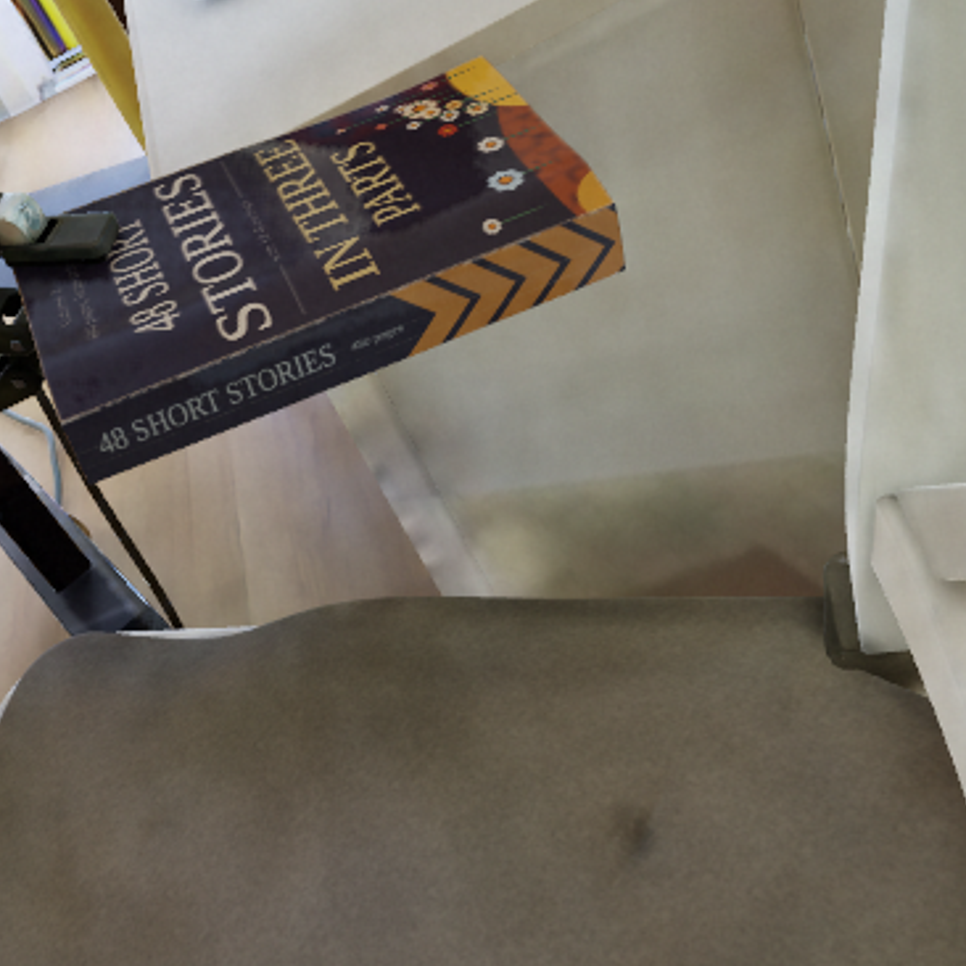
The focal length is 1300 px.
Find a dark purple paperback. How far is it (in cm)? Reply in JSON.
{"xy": [389, 225], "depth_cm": 42.4}
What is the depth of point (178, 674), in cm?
56.7
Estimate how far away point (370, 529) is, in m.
1.32
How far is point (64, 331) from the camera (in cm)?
42.4
